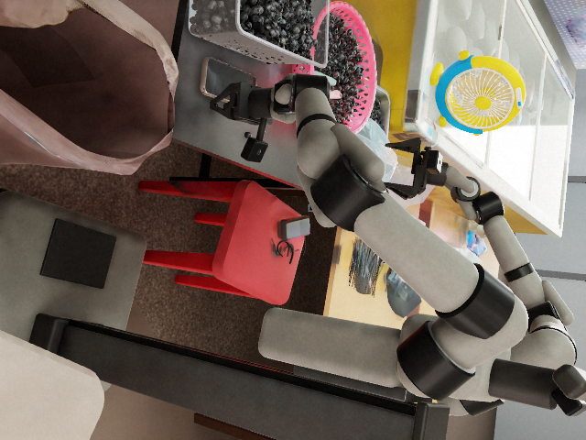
Depth comparison between pixel x=360, y=215 and the red plastic stool seen at x=258, y=225: which is farther? Answer: the red plastic stool seen at x=258, y=225
Measure the straight-line distance from the red plastic stool seen at x=258, y=225 to the clear plastic box seen at x=222, y=15. I need it in meters. Answer: approximately 0.80m
Could you estimate how far the clear plastic box seen at x=222, y=15 is from the camera, in meters? Answer: approximately 1.06m
